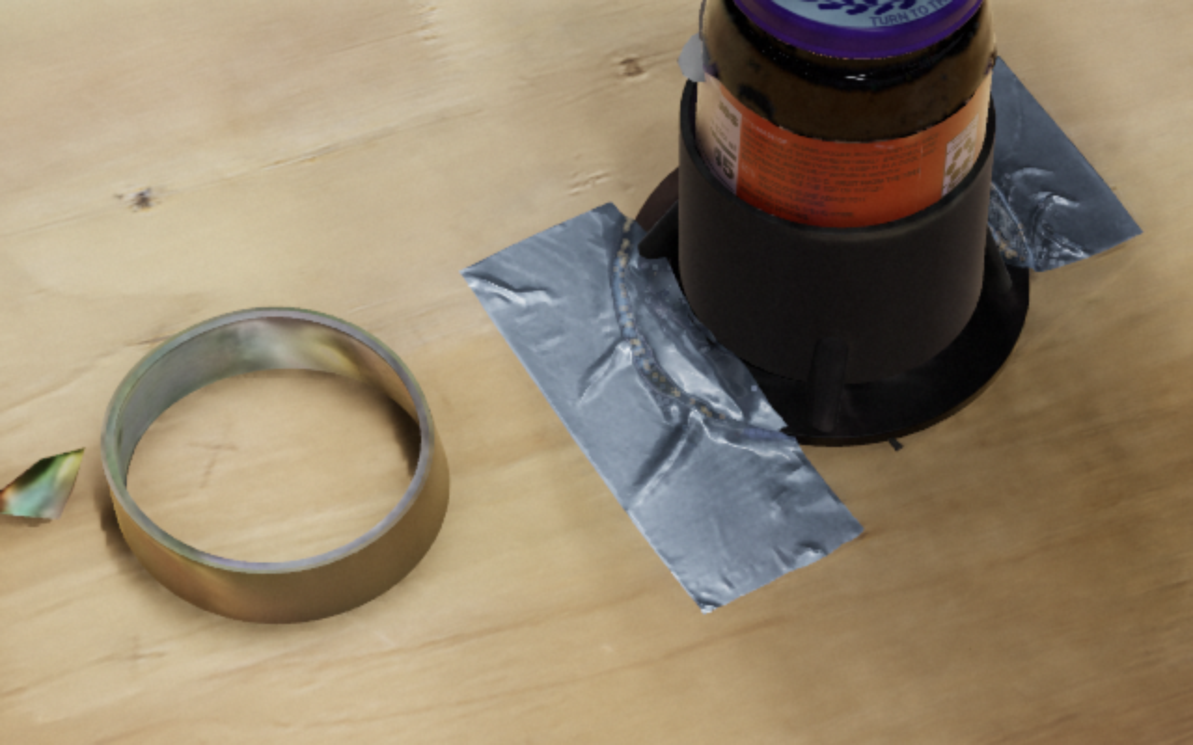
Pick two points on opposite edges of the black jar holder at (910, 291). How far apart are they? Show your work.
True span ≈ 10.1 cm
Opposite edges: (645, 258), (1028, 274)
Span in pixels = sqrt((1028 - 645)^2 + (274 - 258)^2) = 383 px
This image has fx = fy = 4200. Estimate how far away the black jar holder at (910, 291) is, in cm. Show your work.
Depth = focal length * true span / span in pixels = 4200 * 10.1 / 383 = 110.8 cm
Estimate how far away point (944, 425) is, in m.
1.074
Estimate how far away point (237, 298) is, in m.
1.097
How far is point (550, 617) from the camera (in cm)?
103.8
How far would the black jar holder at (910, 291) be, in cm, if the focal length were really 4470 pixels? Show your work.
Depth = focal length * true span / span in pixels = 4470 * 10.1 / 383 = 117.9 cm
